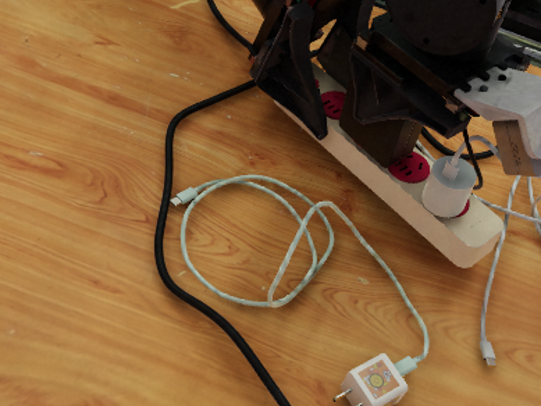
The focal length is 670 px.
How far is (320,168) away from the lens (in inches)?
24.26

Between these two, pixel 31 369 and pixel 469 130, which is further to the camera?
pixel 469 130

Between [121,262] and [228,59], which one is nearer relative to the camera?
[121,262]

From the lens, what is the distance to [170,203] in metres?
0.57

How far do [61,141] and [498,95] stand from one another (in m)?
0.37

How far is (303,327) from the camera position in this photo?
517mm

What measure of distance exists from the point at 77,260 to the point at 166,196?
0.286 ft

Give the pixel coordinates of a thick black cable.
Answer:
[160, 259]

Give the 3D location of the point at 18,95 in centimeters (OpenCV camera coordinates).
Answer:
(-21.9, -9.4, 62.1)

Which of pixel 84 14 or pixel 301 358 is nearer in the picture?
pixel 301 358

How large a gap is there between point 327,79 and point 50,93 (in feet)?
0.81

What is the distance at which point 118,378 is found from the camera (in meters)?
0.48

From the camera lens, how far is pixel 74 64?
653mm

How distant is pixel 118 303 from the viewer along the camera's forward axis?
51.1 cm

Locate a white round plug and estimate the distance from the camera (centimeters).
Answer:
(449,192), 50.2 centimeters

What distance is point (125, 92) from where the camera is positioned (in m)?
0.64

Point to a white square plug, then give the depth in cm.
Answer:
(374, 378), 46.3 cm

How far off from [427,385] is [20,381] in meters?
0.29

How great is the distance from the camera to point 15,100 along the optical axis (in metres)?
0.62

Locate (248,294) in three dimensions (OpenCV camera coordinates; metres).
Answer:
(-0.017, 0.071, 0.529)
